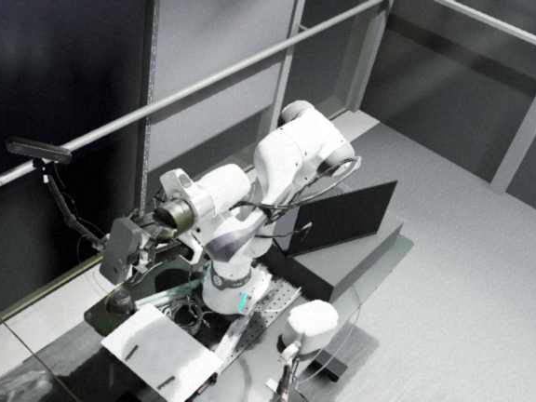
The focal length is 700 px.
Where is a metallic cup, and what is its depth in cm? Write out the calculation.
Pixel: (123, 294)
Opposite edges: (121, 288), (121, 315)
Size in pixels = 315 - 288 = 27 px
Physical size ~ 8.3 cm
Distance = focal length * physical size / size in pixels = 700 * 8.3 / 27 = 215.2 cm
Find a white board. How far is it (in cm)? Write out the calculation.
Pixel: (172, 379)
Opposite edges: (125, 321), (200, 386)
Size in pixels = sqrt((200 - 125)**2 + (386 - 321)**2) = 99 px
Physical size ~ 29.8 cm
Distance = focal length * physical size / size in pixels = 700 * 29.8 / 99 = 210.7 cm
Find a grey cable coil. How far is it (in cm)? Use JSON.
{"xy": [171, 313], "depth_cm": 214.3}
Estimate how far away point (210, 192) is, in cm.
144.1
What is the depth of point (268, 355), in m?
2.08
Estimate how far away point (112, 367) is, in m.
2.12
